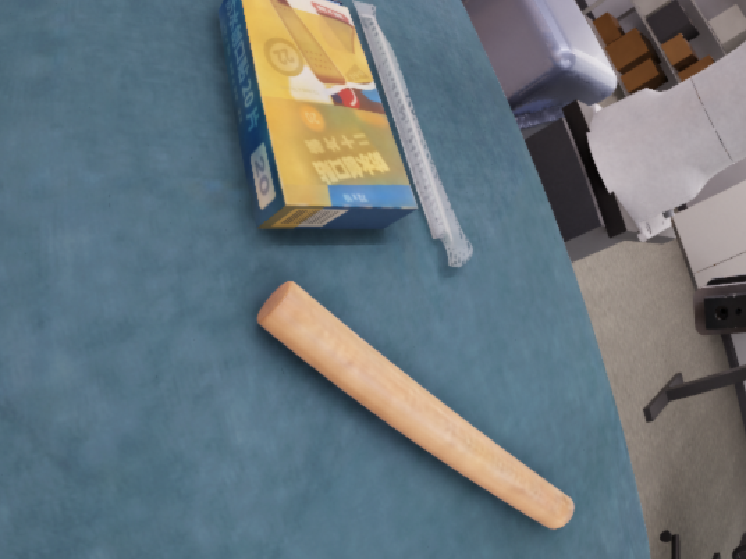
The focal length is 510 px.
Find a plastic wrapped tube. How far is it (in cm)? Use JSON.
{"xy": [422, 177], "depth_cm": 33.3}
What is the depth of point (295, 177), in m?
0.238
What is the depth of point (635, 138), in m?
0.509
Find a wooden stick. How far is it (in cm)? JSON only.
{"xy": [368, 381], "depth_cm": 22.6}
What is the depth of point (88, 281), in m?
0.185
